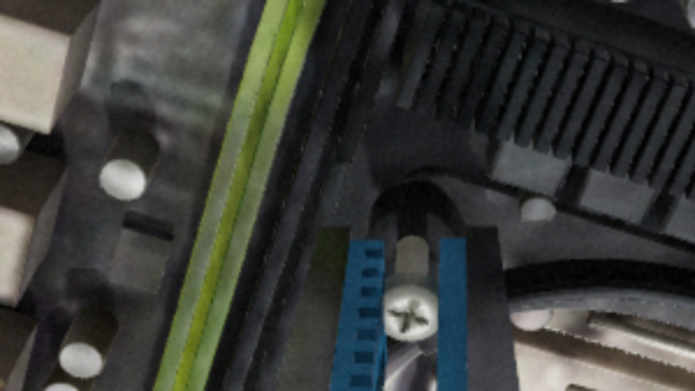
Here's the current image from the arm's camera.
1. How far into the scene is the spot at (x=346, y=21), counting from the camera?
Approx. 171 millimetres.
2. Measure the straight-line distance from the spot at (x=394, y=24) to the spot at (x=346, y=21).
Approx. 6 millimetres.
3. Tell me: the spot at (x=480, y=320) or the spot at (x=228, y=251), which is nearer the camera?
The spot at (x=480, y=320).
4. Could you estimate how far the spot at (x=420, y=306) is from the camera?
Approx. 162 millimetres.
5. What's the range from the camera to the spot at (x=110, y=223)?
Approx. 194 millimetres.
